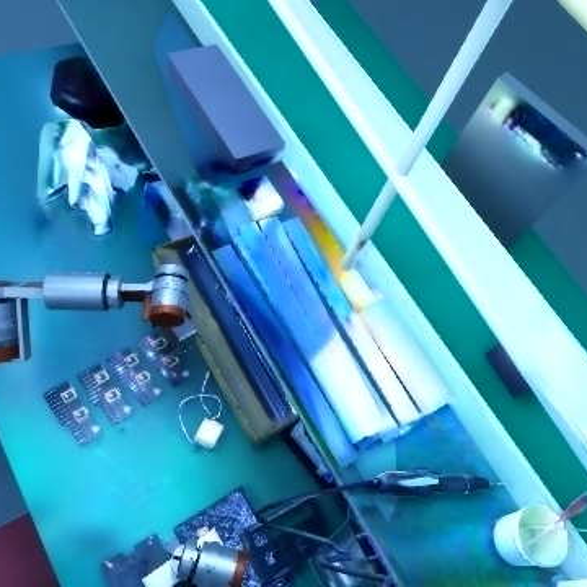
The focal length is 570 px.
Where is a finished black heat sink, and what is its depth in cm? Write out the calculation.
Position in the image: (85, 432)
Edges: (55, 388), (90, 441)
Span in pixels = √((90 − 55)² + (441 − 388)²) = 64 px
True span ≈ 15.3 cm
Depth = focal length × true span / span in pixels = 570 × 15.3 / 64 = 136.3 cm
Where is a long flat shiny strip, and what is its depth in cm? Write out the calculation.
Position in the image: (341, 359)
Edges: (268, 218), (377, 431)
Span in pixels = √((377 − 268)² + (431 − 218)²) = 239 px
True span ≈ 53.4 cm
Depth = focal length × true span / span in pixels = 570 × 53.4 / 239 = 127.4 cm
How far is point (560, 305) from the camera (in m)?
1.84
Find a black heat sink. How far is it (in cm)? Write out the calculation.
Position in the image: (158, 346)
Edges: (146, 335), (180, 384)
Span in pixels = √((180 − 146)² + (384 − 335)²) = 60 px
True span ≈ 15.4 cm
Depth = focal length × true span / span in pixels = 570 × 15.4 / 60 = 146.3 cm
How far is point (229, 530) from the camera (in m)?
1.27
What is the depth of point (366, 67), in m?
2.15
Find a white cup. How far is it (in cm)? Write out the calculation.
Position in the image: (509, 537)
Edges: (492, 535), (567, 535)
Span in pixels = 567 − 492 = 75 px
True span ≈ 13.4 cm
Depth = focal length × true span / span in pixels = 570 × 13.4 / 75 = 101.8 cm
